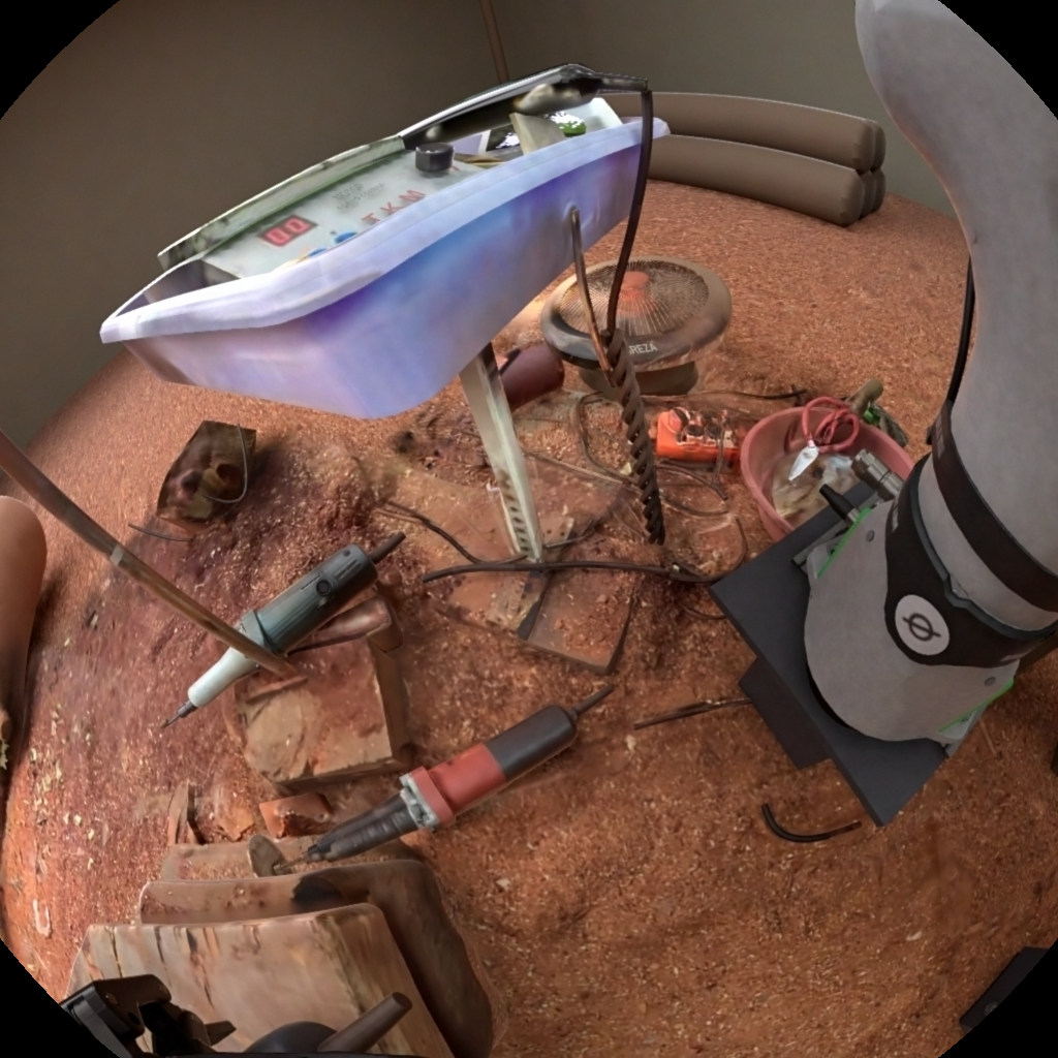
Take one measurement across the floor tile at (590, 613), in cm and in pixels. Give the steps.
Real span ≈ 11.1 cm
Edge pixels: (543, 598), (628, 626)
Span in the image = sqrt((628 - 543)^2 + (626 - 598)^2) = 89 px
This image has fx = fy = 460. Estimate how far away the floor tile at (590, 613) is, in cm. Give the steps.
Distance from the camera = focal length * real span / span in the image = 460 * 11.1 / 89 = 57.4 cm
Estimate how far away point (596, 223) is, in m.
0.230
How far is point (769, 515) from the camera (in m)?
0.520
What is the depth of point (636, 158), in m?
0.230
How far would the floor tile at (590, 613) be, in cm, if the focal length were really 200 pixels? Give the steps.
Distance from the camera = focal length * real span / span in the image = 200 * 11.1 / 89 = 24.9 cm
